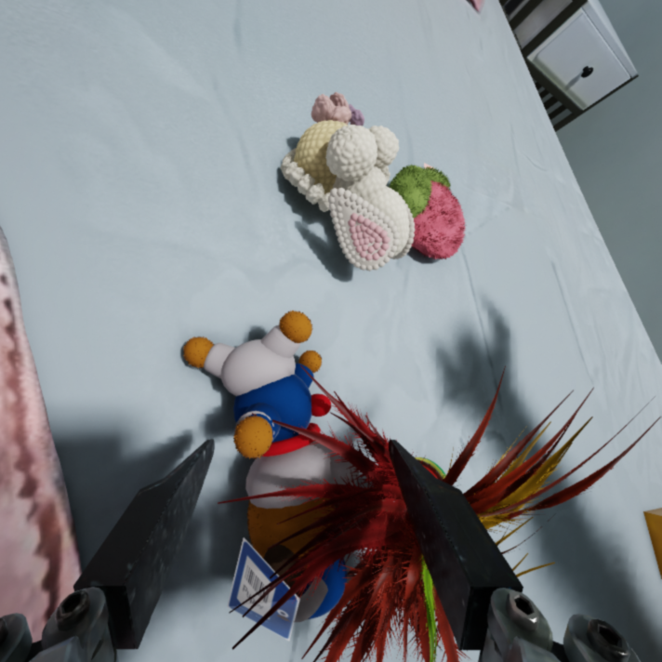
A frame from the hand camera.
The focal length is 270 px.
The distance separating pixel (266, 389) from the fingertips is 3 cm.
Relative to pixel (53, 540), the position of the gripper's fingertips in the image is higher.
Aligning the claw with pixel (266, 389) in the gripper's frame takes 2 cm to the left and 2 cm up.
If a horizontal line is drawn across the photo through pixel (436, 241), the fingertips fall below it.
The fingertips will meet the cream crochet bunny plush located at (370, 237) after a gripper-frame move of 5 cm to the right, 9 cm up and 8 cm forward.
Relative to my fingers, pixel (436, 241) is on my right.
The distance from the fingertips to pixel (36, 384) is 12 cm.
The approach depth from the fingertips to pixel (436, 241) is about 15 cm.
